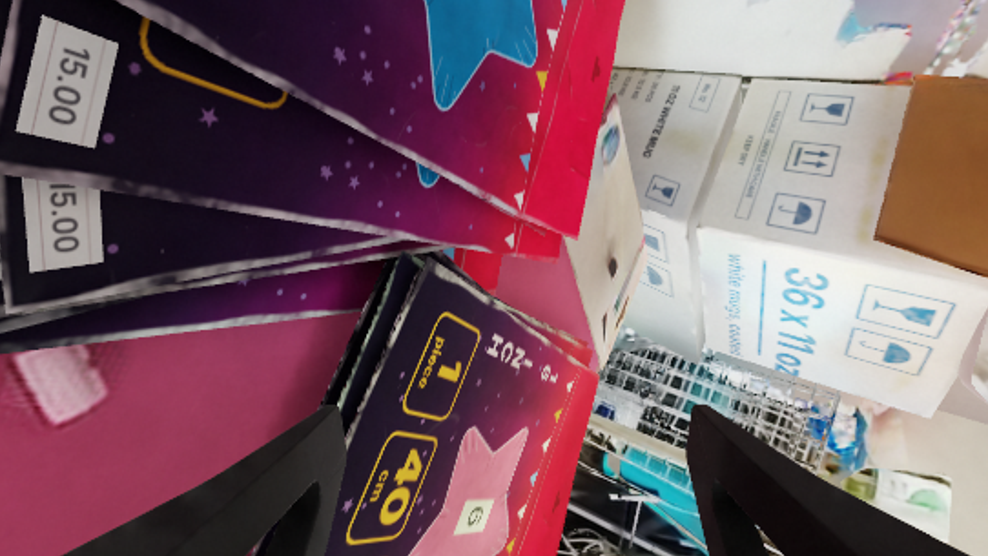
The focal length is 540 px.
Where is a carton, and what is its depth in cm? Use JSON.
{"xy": [864, 250], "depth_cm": 59.2}
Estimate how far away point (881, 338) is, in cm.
66.5
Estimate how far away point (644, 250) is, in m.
0.512
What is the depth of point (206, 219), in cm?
13.1
